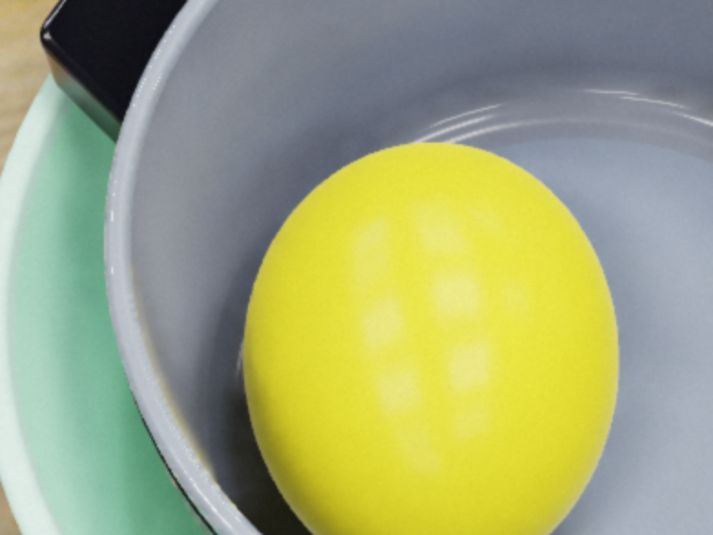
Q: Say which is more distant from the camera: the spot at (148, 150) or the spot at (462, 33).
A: The spot at (462, 33)
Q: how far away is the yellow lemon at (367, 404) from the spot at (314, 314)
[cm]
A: 1.4cm
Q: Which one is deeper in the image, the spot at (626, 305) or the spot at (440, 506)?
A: The spot at (626, 305)
